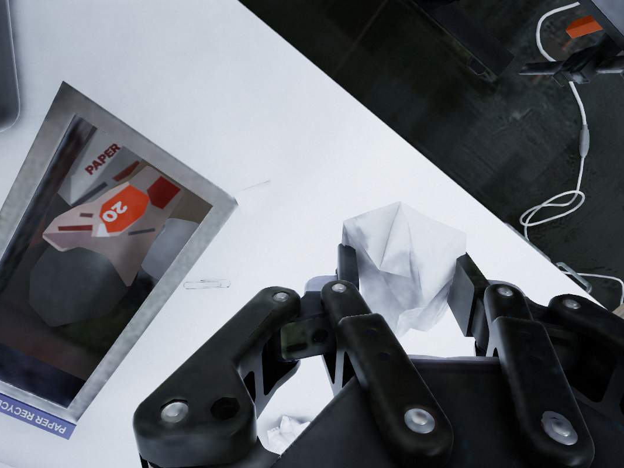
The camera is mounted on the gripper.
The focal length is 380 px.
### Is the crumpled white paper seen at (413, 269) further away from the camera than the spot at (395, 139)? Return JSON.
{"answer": false}

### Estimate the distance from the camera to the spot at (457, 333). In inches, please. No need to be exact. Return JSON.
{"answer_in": 16}

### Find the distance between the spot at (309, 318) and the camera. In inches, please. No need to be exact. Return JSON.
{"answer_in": 5}

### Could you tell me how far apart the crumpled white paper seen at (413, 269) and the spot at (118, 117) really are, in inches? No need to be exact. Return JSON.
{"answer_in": 12}

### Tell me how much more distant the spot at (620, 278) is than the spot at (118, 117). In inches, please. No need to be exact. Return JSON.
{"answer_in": 40}

